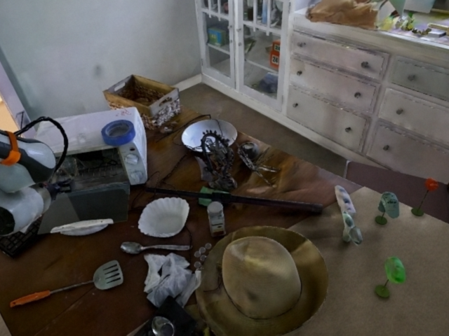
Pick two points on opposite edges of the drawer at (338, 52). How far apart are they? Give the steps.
Physical size ≈ 14.5 cm
Edges: (335, 65), (342, 42)
Size in pixels = sqrt((342 - 335)^2 + (65 - 42)^2) = 24 px
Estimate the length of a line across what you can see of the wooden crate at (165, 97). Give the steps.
Physical size ≈ 35.6 cm
Edges: (104, 90), (178, 112)
Size in pixels = sqrt((178 - 104)^2 + (112 - 90)^2) = 77 px
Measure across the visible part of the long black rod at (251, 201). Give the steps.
Physical size ≈ 44.3 cm
Edges: (179, 194), (322, 209)
Size in pixels = sqrt((322 - 179)^2 + (209 - 194)^2) = 144 px
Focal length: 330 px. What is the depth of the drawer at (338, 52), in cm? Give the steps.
Depth = focal length * physical size / size in pixels = 330 * 14.5 / 24 = 199.4 cm
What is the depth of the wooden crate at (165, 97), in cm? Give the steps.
Depth = focal length * physical size / size in pixels = 330 * 35.6 / 77 = 152.6 cm
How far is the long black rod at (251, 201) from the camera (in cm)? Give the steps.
Depth = focal length * physical size / size in pixels = 330 * 44.3 / 144 = 101.5 cm
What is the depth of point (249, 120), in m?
2.775
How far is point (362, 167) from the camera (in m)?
1.592
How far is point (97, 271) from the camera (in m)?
0.920
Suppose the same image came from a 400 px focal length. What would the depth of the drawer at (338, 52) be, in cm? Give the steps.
Depth = focal length * physical size / size in pixels = 400 * 14.5 / 24 = 241.7 cm
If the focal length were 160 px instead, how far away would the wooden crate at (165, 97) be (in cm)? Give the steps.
Depth = focal length * physical size / size in pixels = 160 * 35.6 / 77 = 74.0 cm
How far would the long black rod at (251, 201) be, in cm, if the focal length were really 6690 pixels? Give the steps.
Depth = focal length * physical size / size in pixels = 6690 * 44.3 / 144 = 2058.1 cm
